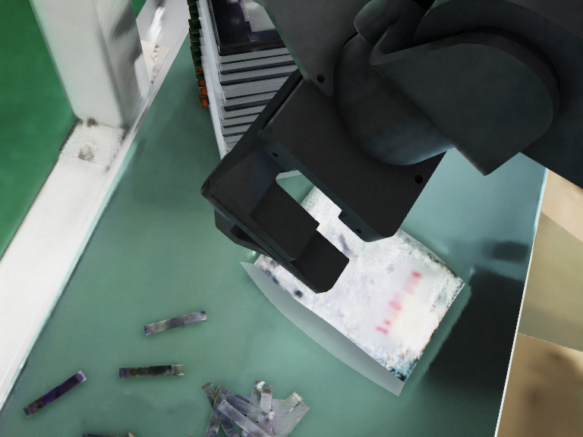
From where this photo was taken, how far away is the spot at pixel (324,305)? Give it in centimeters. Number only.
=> 55.0
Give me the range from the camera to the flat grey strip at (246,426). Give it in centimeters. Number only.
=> 50.6
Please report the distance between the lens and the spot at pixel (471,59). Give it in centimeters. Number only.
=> 22.3
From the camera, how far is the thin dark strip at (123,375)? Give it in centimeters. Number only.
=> 52.9
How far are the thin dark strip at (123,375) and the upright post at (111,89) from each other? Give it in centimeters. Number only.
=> 20.8
